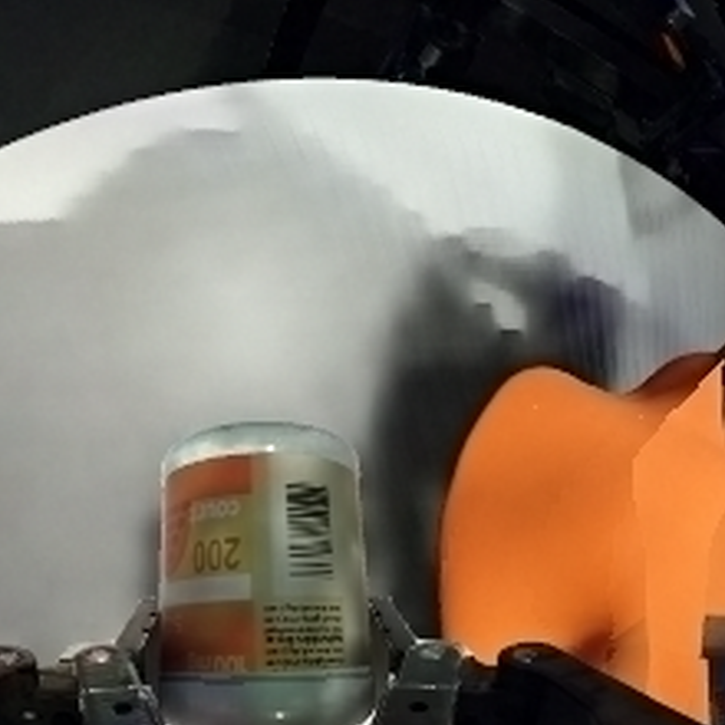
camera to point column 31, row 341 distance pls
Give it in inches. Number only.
6.9

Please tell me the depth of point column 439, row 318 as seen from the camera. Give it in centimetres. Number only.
23.7

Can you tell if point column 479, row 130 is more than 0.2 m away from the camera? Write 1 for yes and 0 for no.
1

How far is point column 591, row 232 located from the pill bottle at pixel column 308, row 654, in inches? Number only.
10.0

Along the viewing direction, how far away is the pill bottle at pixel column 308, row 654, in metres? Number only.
0.117

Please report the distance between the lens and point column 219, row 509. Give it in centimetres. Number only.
13.0

